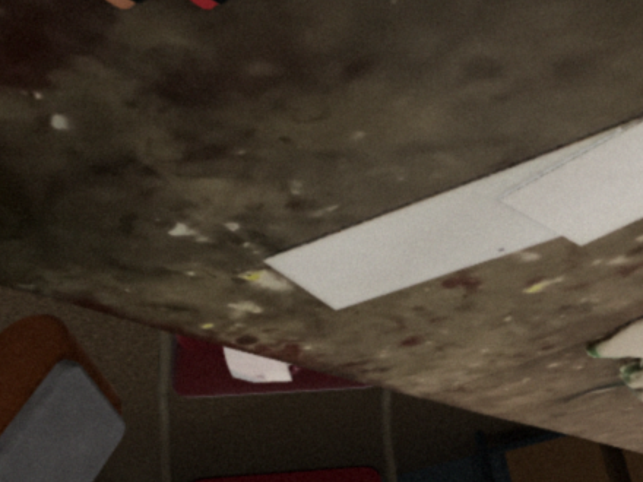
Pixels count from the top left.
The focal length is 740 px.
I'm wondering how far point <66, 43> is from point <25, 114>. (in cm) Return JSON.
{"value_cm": 4.1}

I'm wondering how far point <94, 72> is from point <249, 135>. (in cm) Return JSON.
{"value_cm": 6.7}

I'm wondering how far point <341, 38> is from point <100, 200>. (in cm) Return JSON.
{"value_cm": 13.4}

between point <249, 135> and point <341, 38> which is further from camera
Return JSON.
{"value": "point <249, 135>"}

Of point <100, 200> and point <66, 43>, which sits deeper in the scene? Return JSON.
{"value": "point <100, 200>"}

